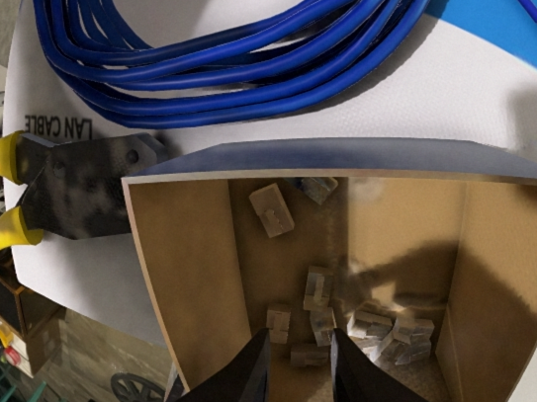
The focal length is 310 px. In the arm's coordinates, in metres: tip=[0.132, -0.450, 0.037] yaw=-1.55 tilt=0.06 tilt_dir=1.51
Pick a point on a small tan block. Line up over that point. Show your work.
Small tan block: pixel (311, 302)
Going straight down, the gripper lands at: (306, 279)
Offset right in the image ~ 0.003 m
Offset up in the image ~ -0.008 m
Image right, in the arm's axes = (cos(yaw), sin(yaw)) = (cos(-1.55), sin(-1.55)) = (0.021, -1.000)
Image up, in the arm's axes = (-sin(yaw), cos(yaw)) = (1.000, 0.021)
Move = offset right * image right + offset up * image up = 0.003 * (0.021, -1.000) + (-0.008) * (1.000, 0.021) = (-0.008, -0.003) m
Goal = tip + move = (0.132, -0.450) + (-0.008, -0.003) = (0.124, -0.453) m
Distance to move = sqrt((-0.008)**2 + (-0.003)**2) = 0.009 m
Lined up already (within 0.02 m)? 0.009 < 0.02, so yes
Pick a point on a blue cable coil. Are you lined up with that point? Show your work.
Blue cable coil: pixel (212, 51)
Going straight down, the gripper lands at: (306, 279)
Offset right in the image ~ -0.036 m
Offset up in the image ~ 0.104 m
Image right, in the arm's axes = (cos(yaw), sin(yaw)) = (cos(-1.55), sin(-1.55)) = (0.021, -1.000)
Image up, in the arm's axes = (-sin(yaw), cos(yaw)) = (1.000, 0.021)
Move = offset right * image right + offset up * image up = -0.036 * (0.021, -1.000) + 0.104 * (1.000, 0.021) = (0.103, 0.038) m
Goal = tip + move = (0.132, -0.450) + (0.103, 0.038) = (0.235, -0.412) m
Distance to move = sqrt(0.103**2 + 0.038**2) = 0.110 m
Lined up (within 0.02 m)? 0.110 >= 0.02, so no
